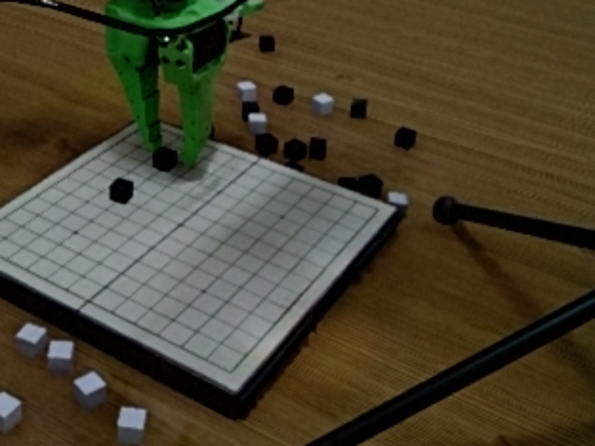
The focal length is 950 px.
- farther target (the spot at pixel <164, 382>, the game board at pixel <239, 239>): the game board at pixel <239, 239>
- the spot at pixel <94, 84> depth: 27.8 inches
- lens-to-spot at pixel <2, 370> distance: 17.9 inches
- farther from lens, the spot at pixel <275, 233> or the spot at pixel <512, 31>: the spot at pixel <512, 31>
